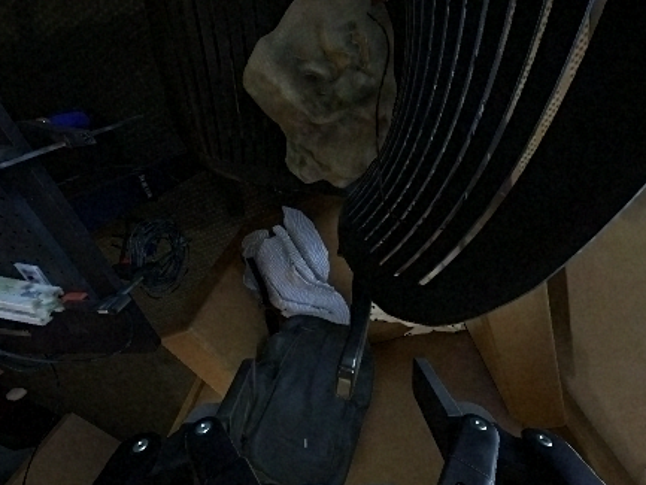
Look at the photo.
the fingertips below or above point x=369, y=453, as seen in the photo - Above.
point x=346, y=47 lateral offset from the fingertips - Right by 3.5cm.
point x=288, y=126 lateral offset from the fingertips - Left by 6.7cm.
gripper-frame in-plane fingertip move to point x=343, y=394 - Right by 1.5cm, down by 8.5cm.
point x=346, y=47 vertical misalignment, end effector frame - Up by 33.8cm.
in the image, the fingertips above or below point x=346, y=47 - Below.
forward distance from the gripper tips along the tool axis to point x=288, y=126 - 34.7cm.
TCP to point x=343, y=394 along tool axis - 7.4cm.
